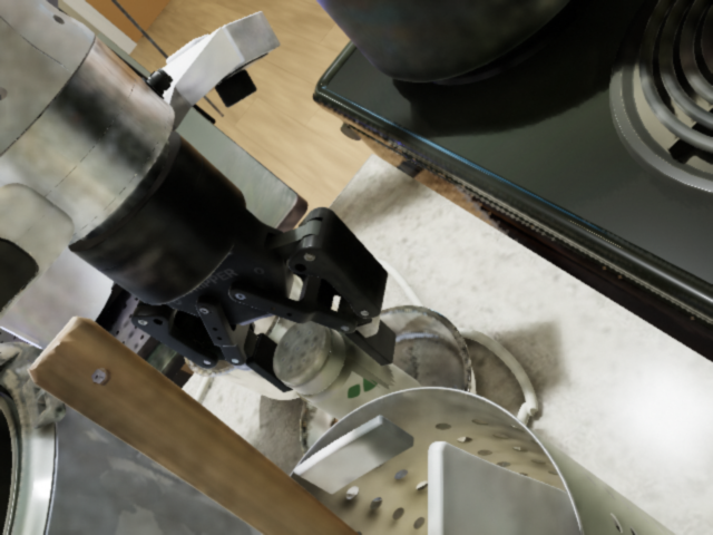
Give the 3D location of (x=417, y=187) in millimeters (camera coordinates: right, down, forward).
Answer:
(49, -64, 581)

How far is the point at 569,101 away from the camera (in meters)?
0.474

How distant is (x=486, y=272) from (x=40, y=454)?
0.299m

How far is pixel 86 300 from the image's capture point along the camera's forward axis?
33.65 inches

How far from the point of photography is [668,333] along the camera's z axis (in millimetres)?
463

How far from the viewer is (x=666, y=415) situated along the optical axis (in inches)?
14.57

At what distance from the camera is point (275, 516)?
0.243 m

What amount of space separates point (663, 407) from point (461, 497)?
26.1cm

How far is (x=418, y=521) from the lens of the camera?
43.1 centimetres

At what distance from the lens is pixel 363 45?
0.541m

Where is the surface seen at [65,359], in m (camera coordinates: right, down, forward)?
(-0.087, 0.027, 0.215)

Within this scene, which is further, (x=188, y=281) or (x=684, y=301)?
(x=684, y=301)

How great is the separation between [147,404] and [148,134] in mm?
127

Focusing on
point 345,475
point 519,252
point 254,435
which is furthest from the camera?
point 254,435

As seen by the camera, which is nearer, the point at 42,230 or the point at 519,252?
the point at 42,230

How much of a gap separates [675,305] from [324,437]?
21.5 cm

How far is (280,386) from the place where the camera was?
443mm
